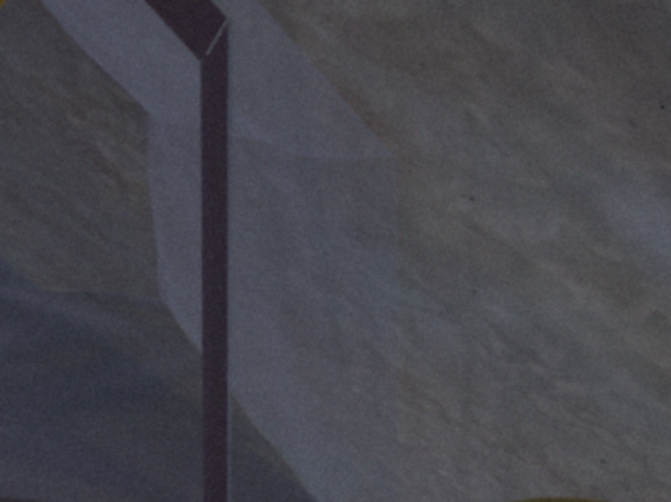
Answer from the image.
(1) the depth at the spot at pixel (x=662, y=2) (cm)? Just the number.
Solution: 27.5
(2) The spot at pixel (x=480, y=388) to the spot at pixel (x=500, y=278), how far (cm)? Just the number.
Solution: 8.0
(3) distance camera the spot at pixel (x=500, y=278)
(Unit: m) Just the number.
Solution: 0.406
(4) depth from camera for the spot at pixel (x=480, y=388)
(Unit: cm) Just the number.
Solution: 47.3
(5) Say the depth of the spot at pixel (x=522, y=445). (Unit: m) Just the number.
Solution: 0.488
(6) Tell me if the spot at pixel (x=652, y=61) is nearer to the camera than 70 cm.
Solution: Yes.
